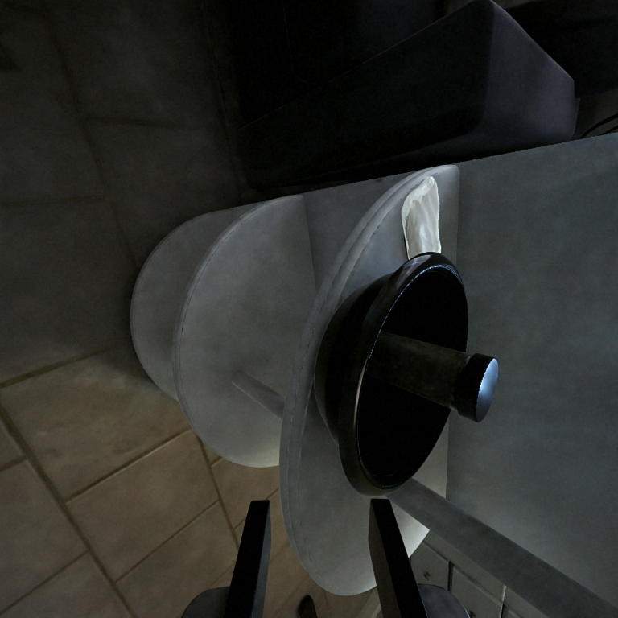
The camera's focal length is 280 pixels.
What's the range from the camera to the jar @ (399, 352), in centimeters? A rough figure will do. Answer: 21cm
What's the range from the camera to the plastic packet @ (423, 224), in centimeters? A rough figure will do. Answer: 25cm
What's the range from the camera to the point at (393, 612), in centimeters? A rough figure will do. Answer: 8cm
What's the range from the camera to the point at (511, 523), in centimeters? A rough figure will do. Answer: 42cm
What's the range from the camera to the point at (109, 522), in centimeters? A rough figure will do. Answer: 70cm
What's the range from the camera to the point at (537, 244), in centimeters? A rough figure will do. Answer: 29cm
